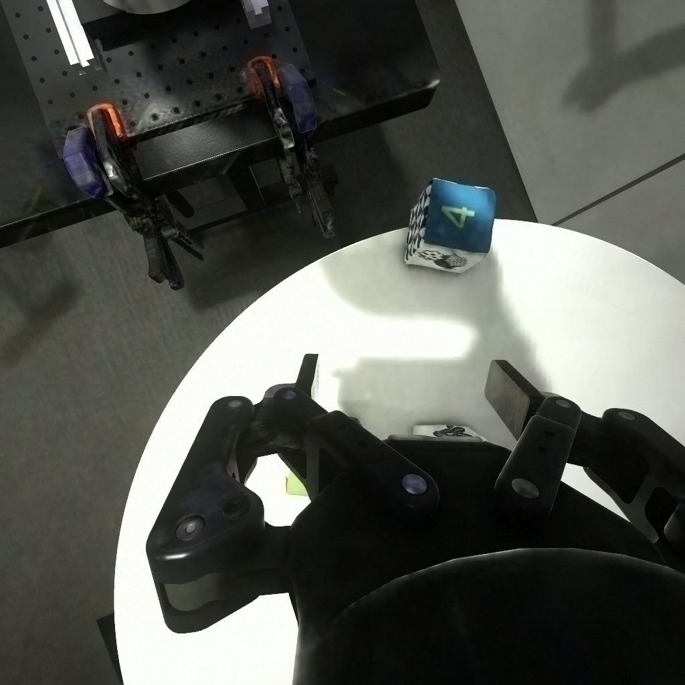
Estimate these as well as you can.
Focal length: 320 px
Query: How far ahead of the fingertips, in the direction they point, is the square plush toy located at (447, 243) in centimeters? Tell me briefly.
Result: Roughly 20.8 cm.
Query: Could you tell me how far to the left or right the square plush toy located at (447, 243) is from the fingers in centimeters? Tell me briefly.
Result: 8.2 cm to the right.
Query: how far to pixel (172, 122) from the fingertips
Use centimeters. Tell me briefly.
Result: About 39.0 cm straight-line.
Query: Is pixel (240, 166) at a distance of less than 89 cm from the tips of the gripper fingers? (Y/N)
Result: Y
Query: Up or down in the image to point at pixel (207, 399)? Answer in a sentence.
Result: It has to go down to point at pixel (207, 399).
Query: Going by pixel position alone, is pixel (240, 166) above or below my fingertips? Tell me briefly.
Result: Pixel (240, 166) appears above the fingertips in the frame.
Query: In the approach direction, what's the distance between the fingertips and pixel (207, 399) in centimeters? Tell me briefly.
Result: About 19.5 cm, forward only.
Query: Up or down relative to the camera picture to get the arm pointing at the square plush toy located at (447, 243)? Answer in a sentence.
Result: Shift up.
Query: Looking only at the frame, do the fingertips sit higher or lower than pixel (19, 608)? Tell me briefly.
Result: The fingertips are higher in the frame.
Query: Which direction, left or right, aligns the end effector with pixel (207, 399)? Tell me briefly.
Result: left
